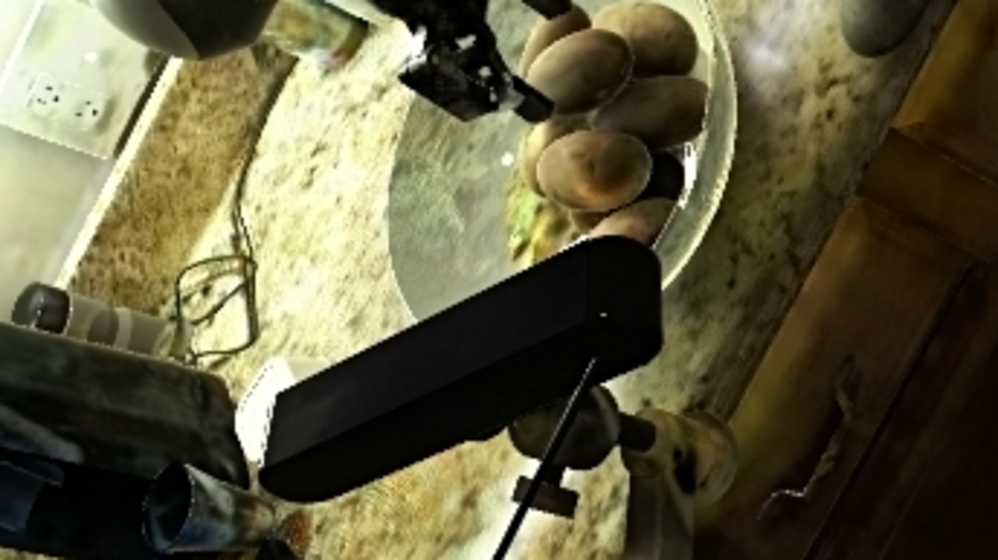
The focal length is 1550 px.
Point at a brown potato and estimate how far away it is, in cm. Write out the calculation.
Position in the image: (581, 82)
Edges: (559, 41), (609, 101)
Size in the image = sqrt((609 - 559)^2 + (101 - 41)^2) = 78 px
Physical size ≈ 4.9 cm
Depth = focal length * physical size / size in the image = 1550 * 4.9 / 78 = 97.4 cm
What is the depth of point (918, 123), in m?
0.981
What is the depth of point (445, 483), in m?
1.078
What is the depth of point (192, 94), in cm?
139.4
